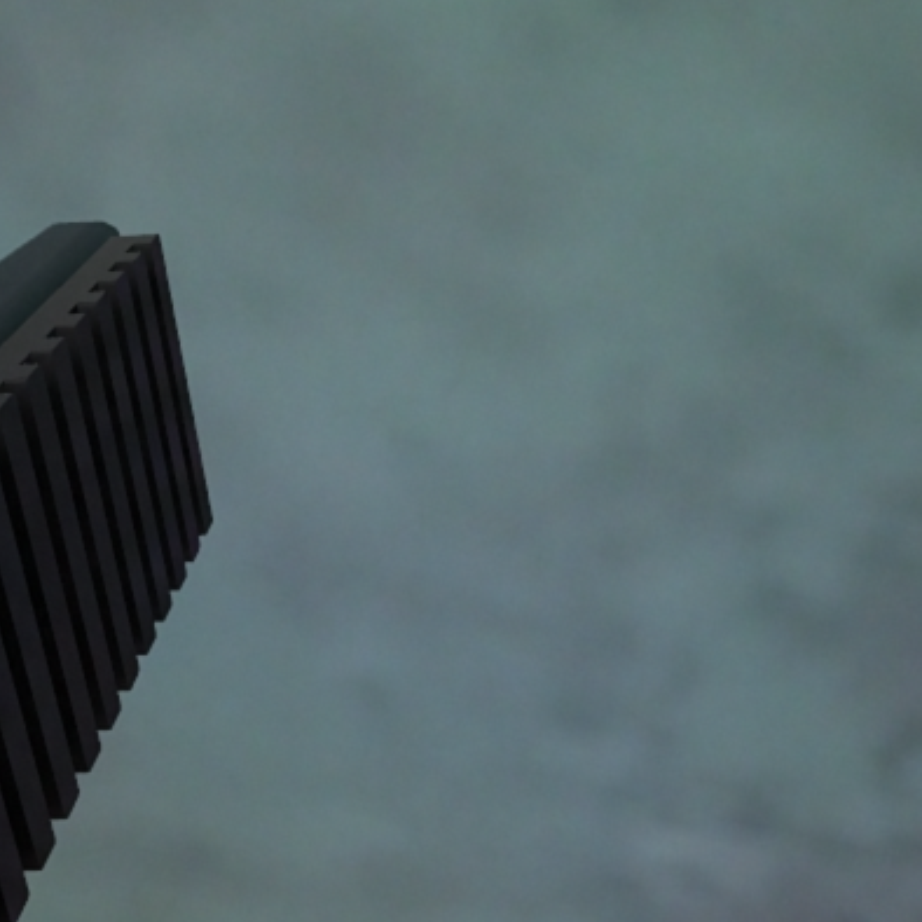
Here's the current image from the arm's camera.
Please check if the fingers are aligned to the spot at pixel (775, 427) within 0.9 inches. Answer: no
Compute the distance between the fingertips and the spot at pixel (703, 235). Answer: 2.6 inches
With 1.1 inches more along my pointing direction, would I still be short of the spot at pixel (581, 333)? Answer: yes
